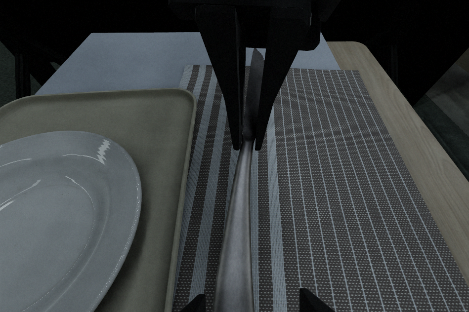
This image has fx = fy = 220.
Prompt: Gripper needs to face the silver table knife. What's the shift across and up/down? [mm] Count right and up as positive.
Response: (-10, 2)

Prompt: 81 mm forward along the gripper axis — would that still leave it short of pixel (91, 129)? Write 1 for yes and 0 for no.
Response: 1

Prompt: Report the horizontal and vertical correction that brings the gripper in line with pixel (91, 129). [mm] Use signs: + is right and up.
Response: (-208, 71)

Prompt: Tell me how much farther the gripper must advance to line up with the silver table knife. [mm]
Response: 5

